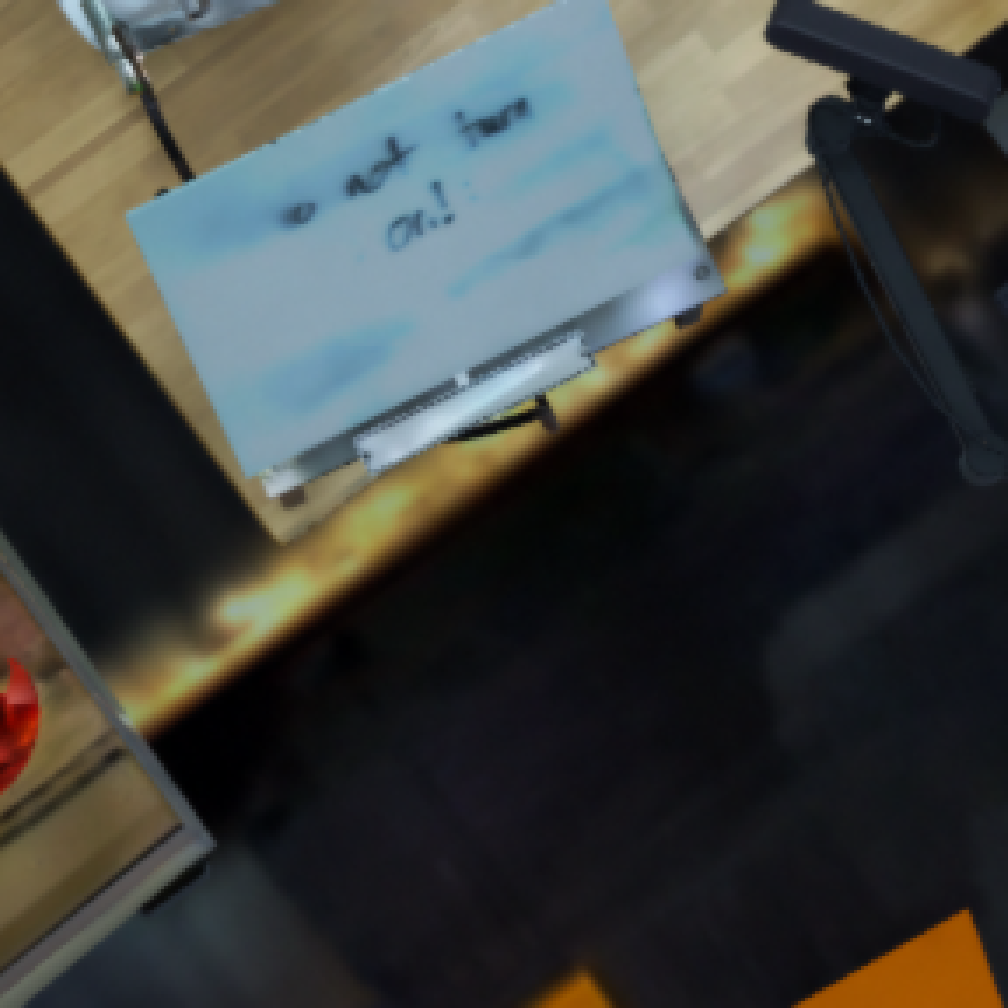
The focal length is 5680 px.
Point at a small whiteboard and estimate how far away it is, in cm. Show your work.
Location: (386, 278)
Edges: (196, 368), (661, 144)
Span in pixels = √((661 - 196)² + (368 - 144)²) = 516 px
True span ≈ 40.0 cm
Distance from the camera = focal length × true span / span in pixels = 5680 × 40.0 / 516 = 440.3 cm
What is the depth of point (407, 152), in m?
4.312
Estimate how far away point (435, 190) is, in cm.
434.5
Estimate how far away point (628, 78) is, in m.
4.343
